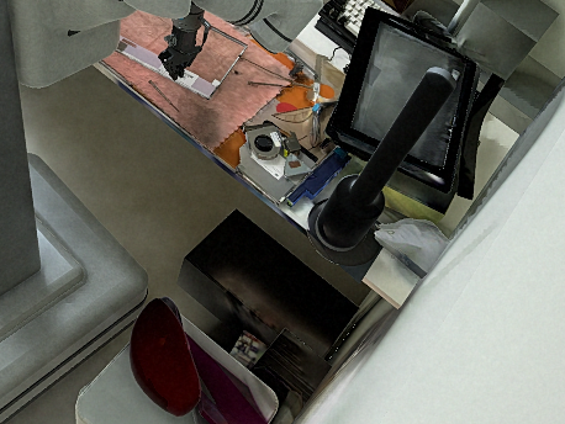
Would you say the grey rectangular block @ (512, 12) or the purple folder @ (228, 407) is farther from the camera?
the grey rectangular block

I want to know how far the spot at (231, 133) is from the camera.
1.30 m

So how far away from us is the laptop fan assembly @ (267, 148) in this picture?
1.28 m

